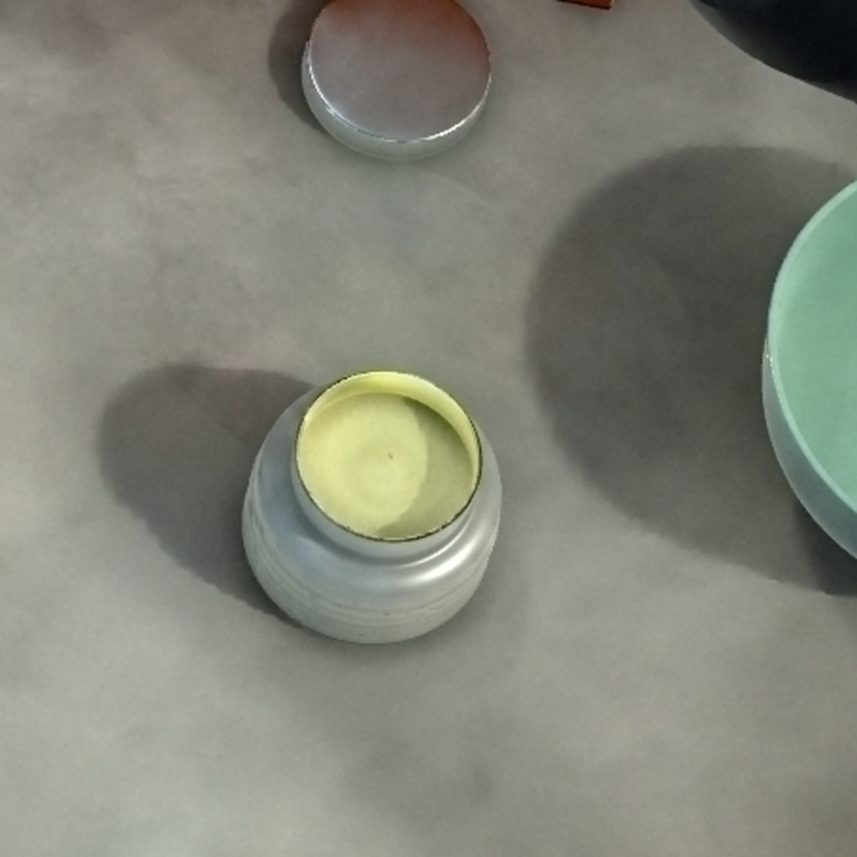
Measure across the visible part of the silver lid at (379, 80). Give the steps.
Real size ≈ 6.4 cm
Opposite edges: (302, 80), (490, 80)
Size in pixels = 490 − 302 = 188 px
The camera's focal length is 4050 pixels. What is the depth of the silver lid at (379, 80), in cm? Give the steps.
Depth = focal length × real size / size in pixels = 4050 × 6.4 / 188 = 137.9 cm
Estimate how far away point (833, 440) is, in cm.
133.1
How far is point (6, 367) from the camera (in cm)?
132.6
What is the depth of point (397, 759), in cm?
128.1
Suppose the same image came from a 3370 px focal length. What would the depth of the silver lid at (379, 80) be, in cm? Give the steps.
Depth = focal length × real size / size in pixels = 3370 × 6.4 / 188 = 114.7 cm
